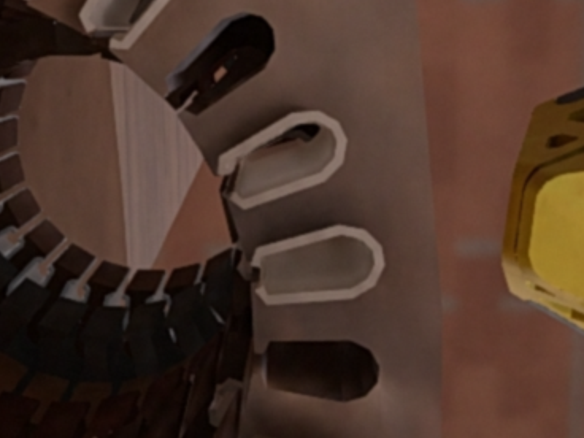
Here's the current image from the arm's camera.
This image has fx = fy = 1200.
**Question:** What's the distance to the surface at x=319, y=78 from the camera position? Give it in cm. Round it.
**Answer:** 12 centimeters

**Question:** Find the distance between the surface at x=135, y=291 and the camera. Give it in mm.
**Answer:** 294 millimeters

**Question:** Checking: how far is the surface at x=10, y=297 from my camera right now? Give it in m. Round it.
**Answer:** 0.27 meters

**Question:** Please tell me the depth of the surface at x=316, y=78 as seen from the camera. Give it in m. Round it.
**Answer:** 0.12 meters

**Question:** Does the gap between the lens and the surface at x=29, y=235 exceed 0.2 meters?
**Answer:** yep

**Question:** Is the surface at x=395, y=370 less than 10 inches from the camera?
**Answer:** yep

